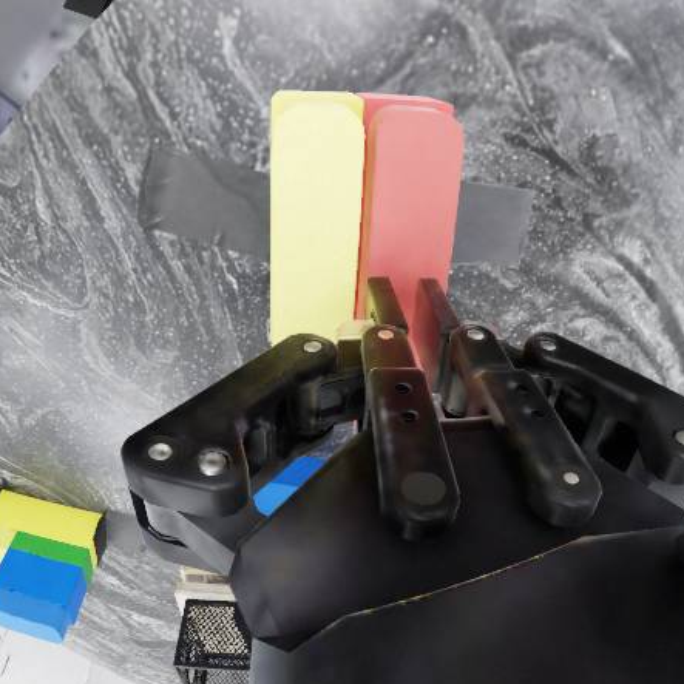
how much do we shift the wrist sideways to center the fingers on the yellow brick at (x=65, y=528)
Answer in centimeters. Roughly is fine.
From here, 22 centimeters left.
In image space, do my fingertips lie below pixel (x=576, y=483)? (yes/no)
No.
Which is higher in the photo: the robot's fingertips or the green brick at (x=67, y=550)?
The robot's fingertips are higher in the photo.
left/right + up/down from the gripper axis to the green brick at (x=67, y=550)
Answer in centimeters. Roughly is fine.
The gripper should go 21 centimeters left and 25 centimeters down.
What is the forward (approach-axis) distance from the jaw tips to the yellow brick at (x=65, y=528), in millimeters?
The yellow brick at (x=65, y=528) is 94 millimeters ahead.
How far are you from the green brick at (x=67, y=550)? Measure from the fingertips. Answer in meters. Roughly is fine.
Approximately 0.34 meters.
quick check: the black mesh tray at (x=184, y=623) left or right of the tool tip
That's left.
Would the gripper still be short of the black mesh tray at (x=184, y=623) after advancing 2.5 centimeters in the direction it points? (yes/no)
yes
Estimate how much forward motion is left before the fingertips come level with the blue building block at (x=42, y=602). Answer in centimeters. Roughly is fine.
2 centimeters forward.
